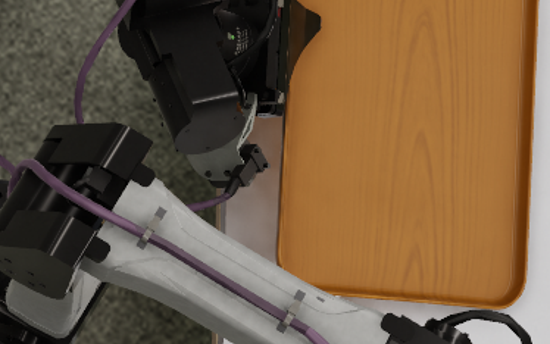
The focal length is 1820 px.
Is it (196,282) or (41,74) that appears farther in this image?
(41,74)

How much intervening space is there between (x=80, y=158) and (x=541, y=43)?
28.45 inches

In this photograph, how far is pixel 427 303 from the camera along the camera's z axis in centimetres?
157.7

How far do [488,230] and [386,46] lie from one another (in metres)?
0.194

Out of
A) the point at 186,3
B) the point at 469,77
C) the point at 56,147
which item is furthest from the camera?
the point at 469,77

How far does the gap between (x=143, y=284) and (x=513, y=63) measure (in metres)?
0.680

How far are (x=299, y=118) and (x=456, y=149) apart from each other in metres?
0.167

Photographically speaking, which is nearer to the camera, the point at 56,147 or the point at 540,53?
the point at 56,147

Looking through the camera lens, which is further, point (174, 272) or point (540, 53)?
point (540, 53)

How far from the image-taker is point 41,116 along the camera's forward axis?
223.5 cm

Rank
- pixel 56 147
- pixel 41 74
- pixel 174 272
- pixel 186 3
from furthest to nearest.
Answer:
pixel 41 74, pixel 186 3, pixel 56 147, pixel 174 272

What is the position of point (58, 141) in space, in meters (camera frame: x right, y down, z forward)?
(-0.135, -0.019, 1.140)

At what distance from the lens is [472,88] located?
1635 millimetres

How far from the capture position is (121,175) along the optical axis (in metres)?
1.065

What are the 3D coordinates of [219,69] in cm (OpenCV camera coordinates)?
(-4.1, -7.5, 134.3)

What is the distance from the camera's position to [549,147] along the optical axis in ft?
5.512

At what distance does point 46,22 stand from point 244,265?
124.1 centimetres

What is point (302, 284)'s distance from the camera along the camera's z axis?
1076 mm

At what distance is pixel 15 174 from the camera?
3.782 ft

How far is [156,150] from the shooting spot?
7.431 ft

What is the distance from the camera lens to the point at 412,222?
1.589 metres

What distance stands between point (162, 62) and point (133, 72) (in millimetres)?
916

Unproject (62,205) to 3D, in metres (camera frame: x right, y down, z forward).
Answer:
(-0.130, 0.020, 1.116)
